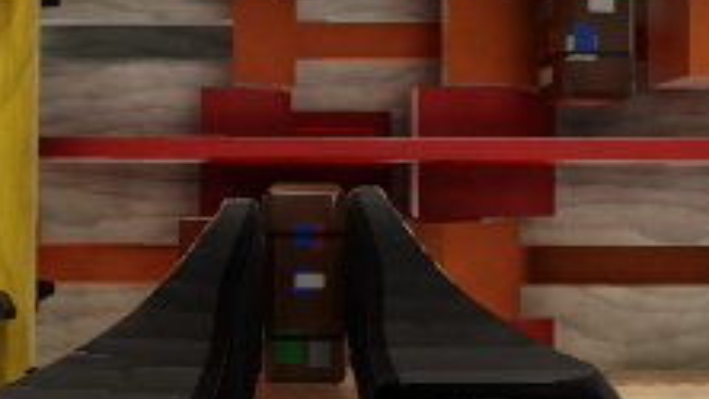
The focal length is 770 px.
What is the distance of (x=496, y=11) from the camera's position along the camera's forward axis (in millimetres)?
160

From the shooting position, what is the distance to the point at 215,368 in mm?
80

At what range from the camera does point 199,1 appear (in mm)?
163

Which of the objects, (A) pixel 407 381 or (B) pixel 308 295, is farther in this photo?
(B) pixel 308 295

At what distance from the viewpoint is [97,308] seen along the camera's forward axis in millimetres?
164

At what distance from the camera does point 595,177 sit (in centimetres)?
16.8

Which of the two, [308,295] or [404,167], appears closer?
[308,295]

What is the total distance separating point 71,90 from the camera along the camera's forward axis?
163 mm

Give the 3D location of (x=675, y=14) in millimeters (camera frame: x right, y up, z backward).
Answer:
(63, 37, -154)

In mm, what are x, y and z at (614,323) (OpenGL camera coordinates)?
(55, -26, -169)

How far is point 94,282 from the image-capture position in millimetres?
164

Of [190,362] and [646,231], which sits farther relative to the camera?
[646,231]

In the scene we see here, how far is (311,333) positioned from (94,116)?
69mm

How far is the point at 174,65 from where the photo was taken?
16.4 centimetres

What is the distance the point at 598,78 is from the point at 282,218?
6.7 centimetres

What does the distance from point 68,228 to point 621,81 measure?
11.7 cm

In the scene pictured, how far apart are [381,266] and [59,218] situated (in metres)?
0.09
